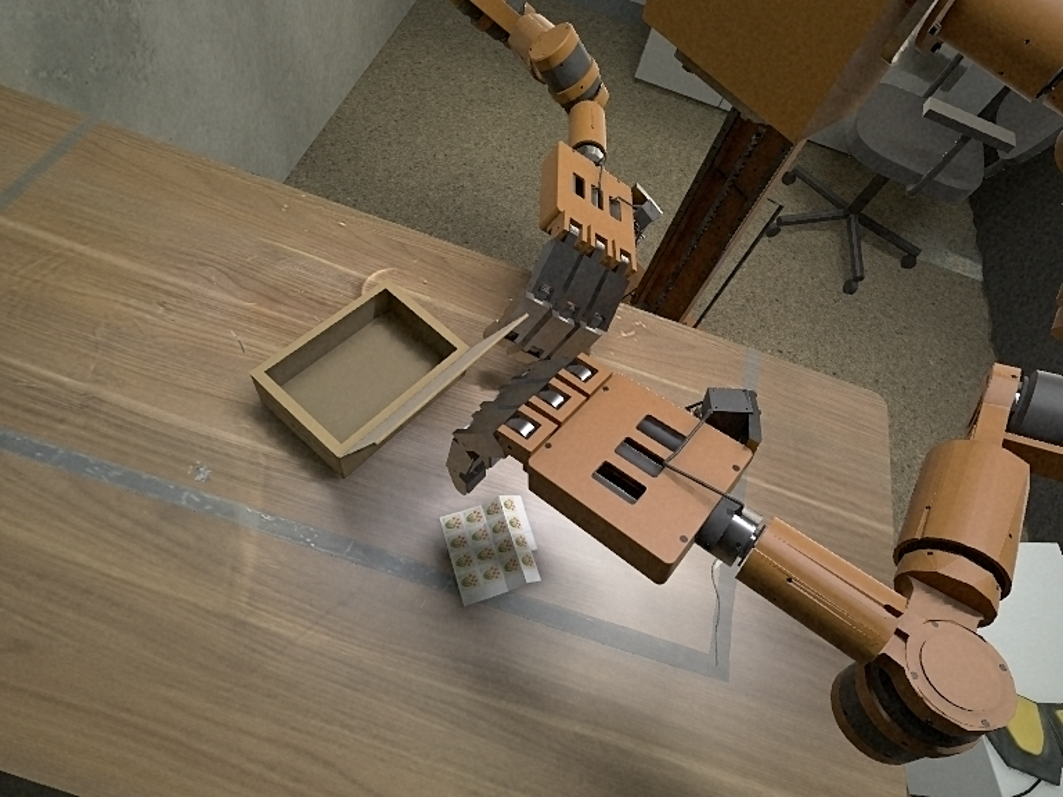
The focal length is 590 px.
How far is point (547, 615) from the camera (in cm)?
64.4
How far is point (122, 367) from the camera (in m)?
0.691
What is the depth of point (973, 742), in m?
0.358
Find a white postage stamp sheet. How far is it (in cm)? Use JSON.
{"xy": [487, 561], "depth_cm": 65.5}
